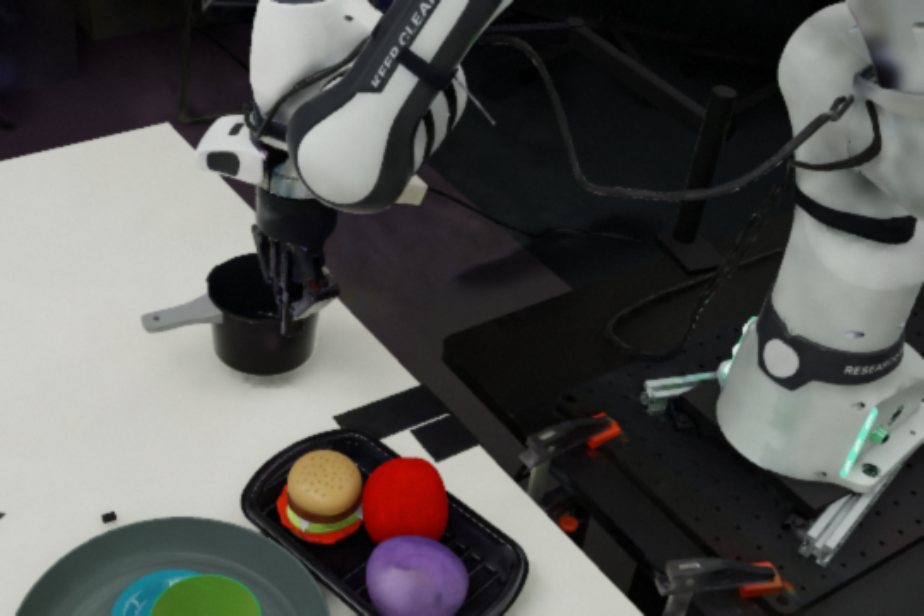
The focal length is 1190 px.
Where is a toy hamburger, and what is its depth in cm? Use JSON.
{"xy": [331, 498], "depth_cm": 101.4}
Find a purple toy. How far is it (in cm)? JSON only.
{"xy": [416, 563], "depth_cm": 95.5}
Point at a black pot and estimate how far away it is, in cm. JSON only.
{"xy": [238, 288], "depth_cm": 124.3}
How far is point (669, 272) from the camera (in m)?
1.378
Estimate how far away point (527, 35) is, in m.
1.489
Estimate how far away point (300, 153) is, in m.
0.879
